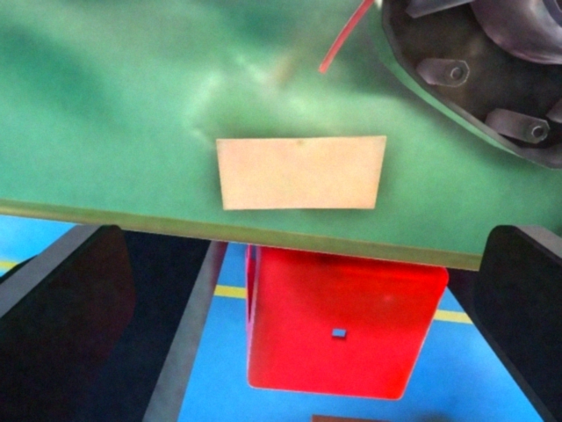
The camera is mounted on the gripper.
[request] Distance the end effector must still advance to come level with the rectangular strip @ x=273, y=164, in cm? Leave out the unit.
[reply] 4.2
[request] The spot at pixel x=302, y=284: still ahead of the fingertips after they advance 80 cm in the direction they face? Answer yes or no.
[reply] No
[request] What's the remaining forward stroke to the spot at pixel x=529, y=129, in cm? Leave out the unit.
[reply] 2.8
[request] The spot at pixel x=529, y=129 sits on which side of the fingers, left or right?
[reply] right
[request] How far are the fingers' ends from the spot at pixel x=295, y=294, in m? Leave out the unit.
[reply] 0.433
